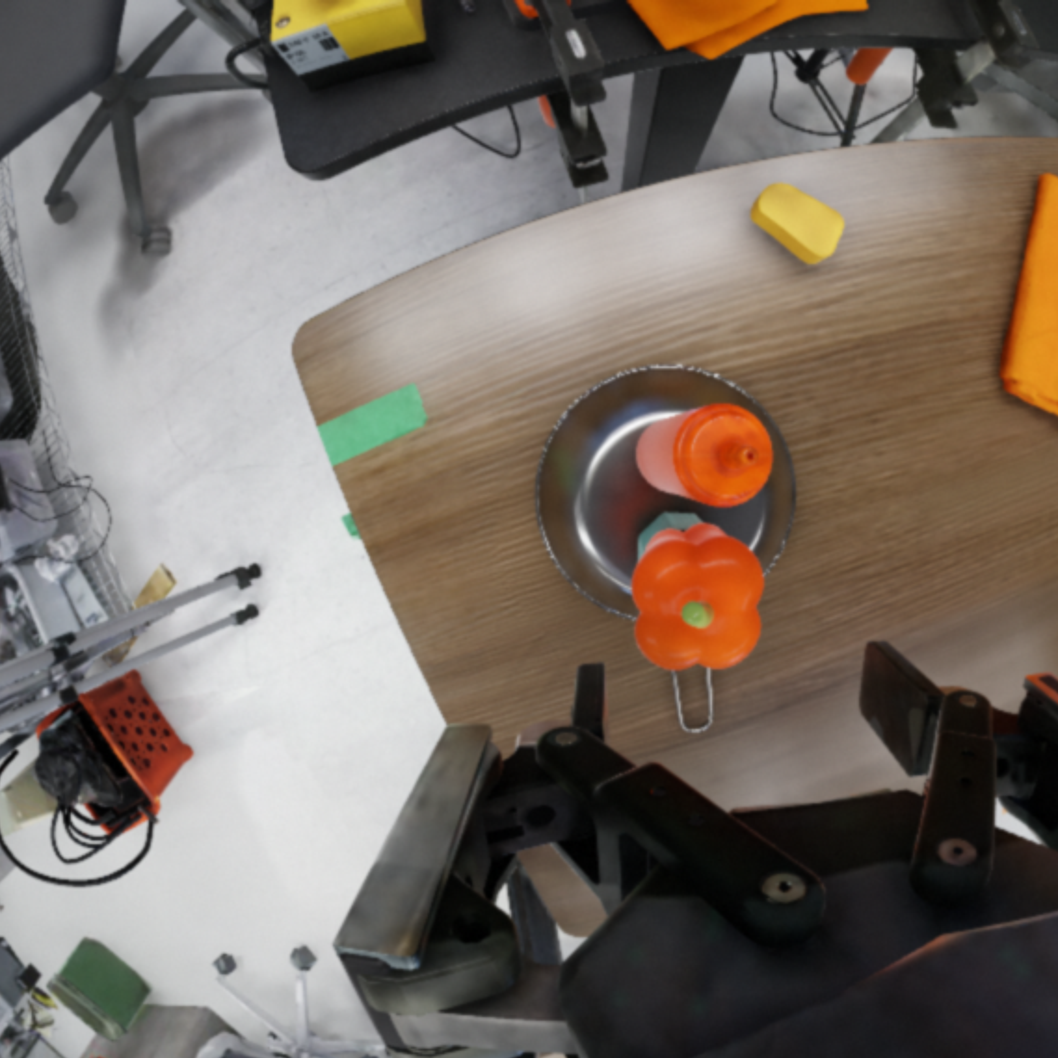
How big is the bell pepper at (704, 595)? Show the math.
Real size ~ 4.3 cm
Edges: (632, 595), (760, 595)
Size in pixels = 760 - 632 = 128 px
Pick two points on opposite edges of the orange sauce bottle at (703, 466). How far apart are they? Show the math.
Real size ~ 3.1 cm
Edges: (703, 407), (703, 503)
Size in pixels = 503 - 407 = 96 px
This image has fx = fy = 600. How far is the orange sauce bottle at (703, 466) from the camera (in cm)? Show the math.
Depth = focal length * real size / size in pixels = 600 * 3.1 / 96 = 19.4 cm
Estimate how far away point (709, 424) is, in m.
0.179
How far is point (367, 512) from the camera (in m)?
0.305
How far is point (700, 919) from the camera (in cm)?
7.0
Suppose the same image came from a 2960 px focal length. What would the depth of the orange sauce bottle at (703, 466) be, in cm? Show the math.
Depth = focal length * real size / size in pixels = 2960 * 3.1 / 96 = 95.6 cm
